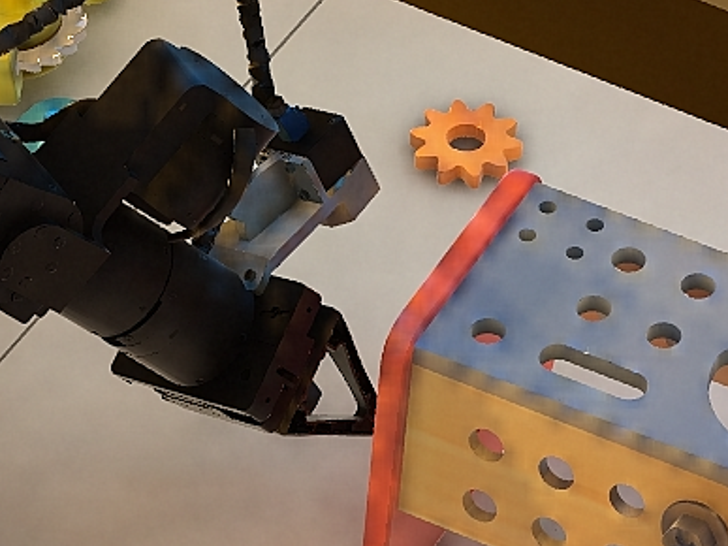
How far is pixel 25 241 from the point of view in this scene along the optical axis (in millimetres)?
2273

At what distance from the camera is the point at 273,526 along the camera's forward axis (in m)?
2.487

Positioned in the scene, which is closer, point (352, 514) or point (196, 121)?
point (196, 121)

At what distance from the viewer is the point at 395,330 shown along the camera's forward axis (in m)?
2.356

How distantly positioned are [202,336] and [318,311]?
6.3cm

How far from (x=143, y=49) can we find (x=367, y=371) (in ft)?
0.953

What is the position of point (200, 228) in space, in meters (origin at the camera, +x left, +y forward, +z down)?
(0.072, 2.357, -0.019)

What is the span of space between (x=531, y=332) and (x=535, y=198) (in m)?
0.084

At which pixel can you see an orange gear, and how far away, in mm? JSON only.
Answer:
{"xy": [461, 119], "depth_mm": 2668}

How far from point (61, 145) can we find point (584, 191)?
1.295 feet

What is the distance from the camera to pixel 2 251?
2270 millimetres

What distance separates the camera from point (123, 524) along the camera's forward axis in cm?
248.8

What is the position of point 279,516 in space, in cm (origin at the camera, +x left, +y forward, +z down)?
(3.9, 249.1, 11.4)

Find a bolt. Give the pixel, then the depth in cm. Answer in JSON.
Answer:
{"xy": [695, 526], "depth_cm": 231.6}

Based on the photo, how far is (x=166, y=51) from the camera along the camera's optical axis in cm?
232.1

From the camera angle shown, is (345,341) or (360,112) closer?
(345,341)

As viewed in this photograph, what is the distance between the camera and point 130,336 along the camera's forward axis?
7.766ft

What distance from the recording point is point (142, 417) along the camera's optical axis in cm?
253.6

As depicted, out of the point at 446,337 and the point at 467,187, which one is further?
the point at 467,187
